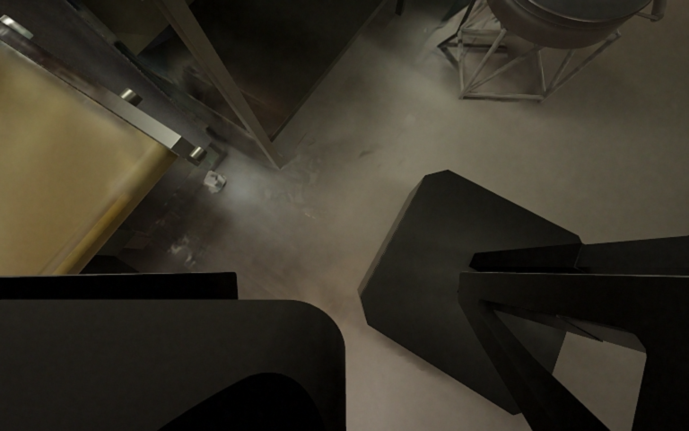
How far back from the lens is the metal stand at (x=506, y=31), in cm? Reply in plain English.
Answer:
In camera coordinates, the metal stand at (x=506, y=31) has a depth of 82 cm.
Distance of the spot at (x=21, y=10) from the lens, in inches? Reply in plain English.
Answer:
The spot at (x=21, y=10) has a depth from the camera of 17 in.
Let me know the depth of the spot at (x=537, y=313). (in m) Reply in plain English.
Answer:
From where the picture was taken, the spot at (x=537, y=313) is about 0.43 m away.
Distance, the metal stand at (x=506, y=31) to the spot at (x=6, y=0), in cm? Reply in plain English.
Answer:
A string stretched from the metal stand at (x=506, y=31) to the spot at (x=6, y=0) would measure 131 cm.
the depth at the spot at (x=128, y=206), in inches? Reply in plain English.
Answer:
Along the camera's viewing axis, the spot at (x=128, y=206) is 11 in out.
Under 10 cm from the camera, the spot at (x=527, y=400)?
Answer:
Yep
